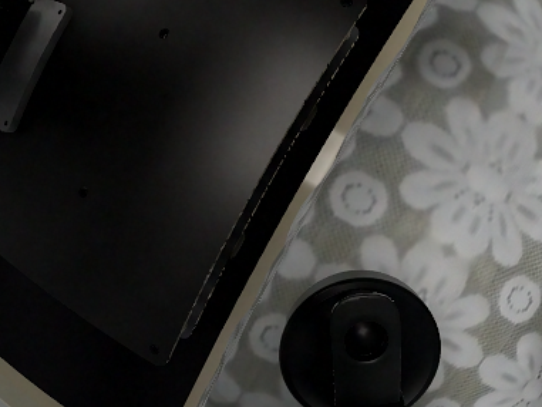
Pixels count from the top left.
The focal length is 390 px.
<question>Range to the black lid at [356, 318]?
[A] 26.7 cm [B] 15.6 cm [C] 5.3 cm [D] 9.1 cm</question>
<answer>B</answer>
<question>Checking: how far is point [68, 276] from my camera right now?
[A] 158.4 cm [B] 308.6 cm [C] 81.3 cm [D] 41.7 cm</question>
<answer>D</answer>
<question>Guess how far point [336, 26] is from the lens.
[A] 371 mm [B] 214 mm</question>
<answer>A</answer>
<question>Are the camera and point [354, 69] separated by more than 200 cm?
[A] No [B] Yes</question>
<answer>A</answer>
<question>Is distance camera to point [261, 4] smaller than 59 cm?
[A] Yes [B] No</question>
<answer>A</answer>
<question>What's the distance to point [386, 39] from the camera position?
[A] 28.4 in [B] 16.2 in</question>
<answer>A</answer>
